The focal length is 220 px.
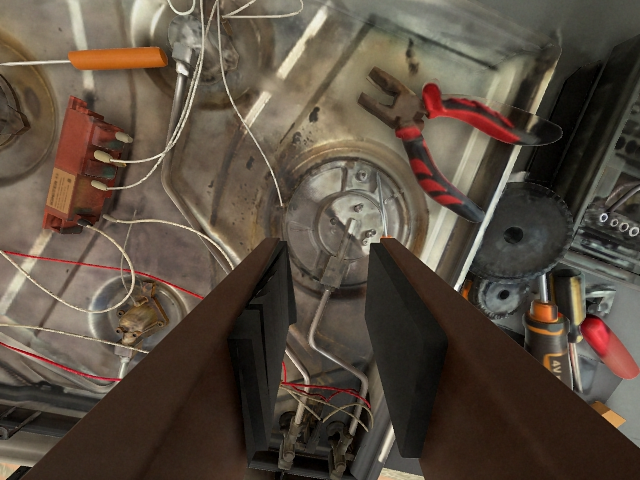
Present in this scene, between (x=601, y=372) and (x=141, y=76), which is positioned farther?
(x=601, y=372)

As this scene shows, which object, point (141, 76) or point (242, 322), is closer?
point (242, 322)

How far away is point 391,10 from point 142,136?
23.3 cm

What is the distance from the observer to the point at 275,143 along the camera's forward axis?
0.663ft

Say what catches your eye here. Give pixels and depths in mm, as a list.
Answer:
- large dark grey gear (518, 246): 199 mm
- red tool handle (613, 350): 248 mm
- red ignition module (80, 197): 173 mm

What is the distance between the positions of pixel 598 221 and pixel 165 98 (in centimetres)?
39.4

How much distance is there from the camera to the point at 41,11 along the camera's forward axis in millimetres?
170

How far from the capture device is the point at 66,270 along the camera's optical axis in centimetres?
20.5

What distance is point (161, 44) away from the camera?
0.607 ft

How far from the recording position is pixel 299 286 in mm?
223

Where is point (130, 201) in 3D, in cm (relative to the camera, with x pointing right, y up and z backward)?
(-16.9, 3.4, -19.6)

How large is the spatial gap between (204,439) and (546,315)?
32.5cm

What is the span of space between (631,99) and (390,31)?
213mm

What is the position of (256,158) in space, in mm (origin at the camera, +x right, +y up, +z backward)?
(-59, 75, -203)

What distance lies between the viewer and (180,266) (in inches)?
8.23

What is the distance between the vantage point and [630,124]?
0.638 feet

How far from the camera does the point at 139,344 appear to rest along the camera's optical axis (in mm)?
210

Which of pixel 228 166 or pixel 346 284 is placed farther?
pixel 346 284
